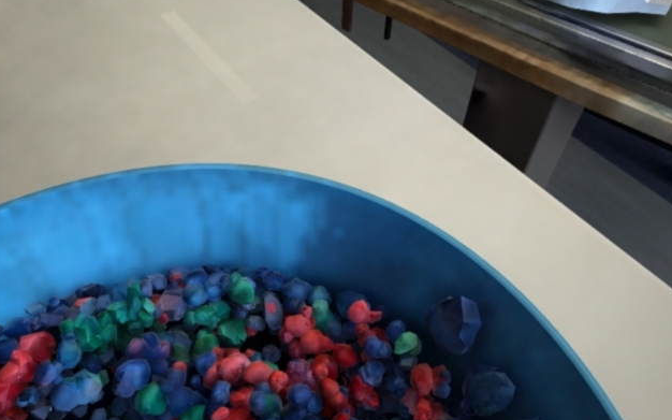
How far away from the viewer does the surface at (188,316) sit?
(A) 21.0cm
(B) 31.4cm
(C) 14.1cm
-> C
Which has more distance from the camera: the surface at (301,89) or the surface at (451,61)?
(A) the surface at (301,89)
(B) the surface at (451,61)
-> B
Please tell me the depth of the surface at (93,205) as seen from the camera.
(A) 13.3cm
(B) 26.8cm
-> A
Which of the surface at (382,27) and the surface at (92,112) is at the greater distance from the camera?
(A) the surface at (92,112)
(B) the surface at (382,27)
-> B
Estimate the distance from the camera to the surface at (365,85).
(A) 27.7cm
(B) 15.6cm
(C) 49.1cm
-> A
